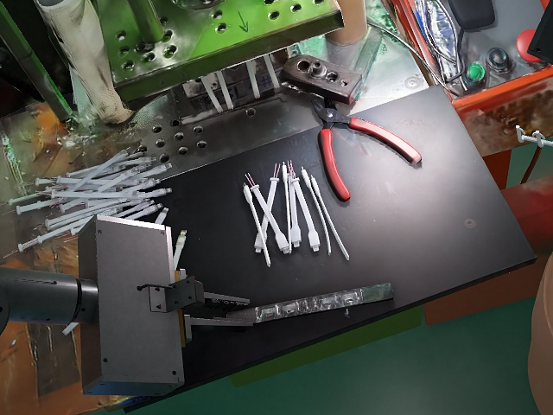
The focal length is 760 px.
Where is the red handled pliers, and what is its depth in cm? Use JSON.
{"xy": [406, 150], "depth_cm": 89.5}
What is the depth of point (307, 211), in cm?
88.3
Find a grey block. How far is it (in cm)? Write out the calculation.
Location: (315, 81)
Edges: (298, 55), (368, 75)
Size in the image = √((368 − 298)² + (75 − 55)²) = 73 px
True size ≈ 9.3 cm
Depth = focal length × true size / size in the image = 760 × 9.3 / 73 = 96.8 cm
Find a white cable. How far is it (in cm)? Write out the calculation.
Location: (137, 201)
Edges: (47, 227), (146, 198)
Size in the image = √((146 − 47)² + (227 − 198)²) = 103 px
True size ≈ 12.4 cm
Depth = focal length × true size / size in the image = 760 × 12.4 / 103 = 91.5 cm
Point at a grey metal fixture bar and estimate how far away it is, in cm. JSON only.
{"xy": [378, 294], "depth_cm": 80.1}
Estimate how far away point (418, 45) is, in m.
0.993
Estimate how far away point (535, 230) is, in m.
1.379
